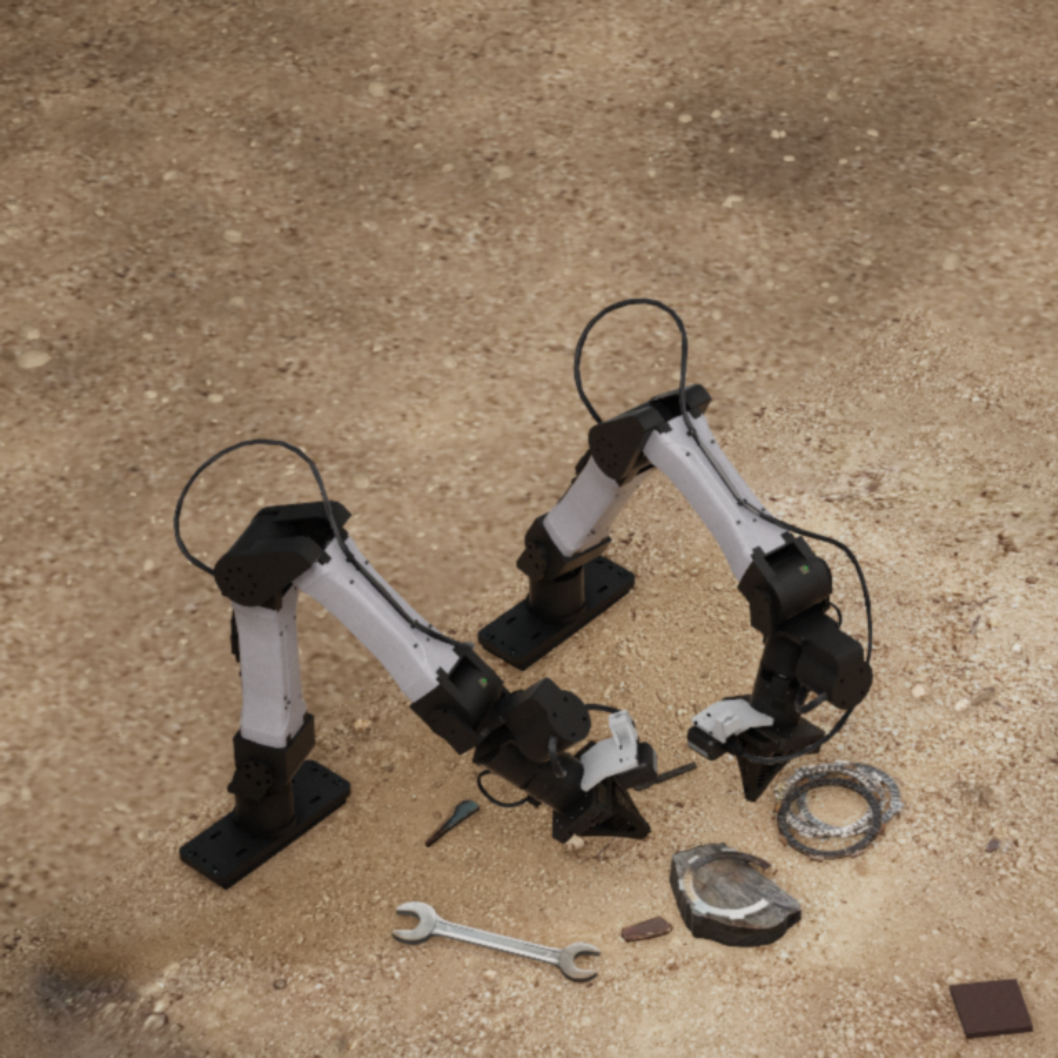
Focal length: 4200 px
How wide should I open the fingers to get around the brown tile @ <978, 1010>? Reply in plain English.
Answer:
The estimated width of the brown tile @ <978, 1010> is 0.07 m.
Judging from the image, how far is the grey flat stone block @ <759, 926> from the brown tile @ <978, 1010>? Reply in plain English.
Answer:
As the crow flies, the grey flat stone block @ <759, 926> to the brown tile @ <978, 1010> is 0.25 m.
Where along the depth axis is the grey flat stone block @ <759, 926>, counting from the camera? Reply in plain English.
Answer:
Measured from the camera, the grey flat stone block @ <759, 926> is 4.40 m away.
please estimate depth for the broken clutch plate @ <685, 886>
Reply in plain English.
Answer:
Measured from the camera, the broken clutch plate @ <685, 886> is 4.43 m away.
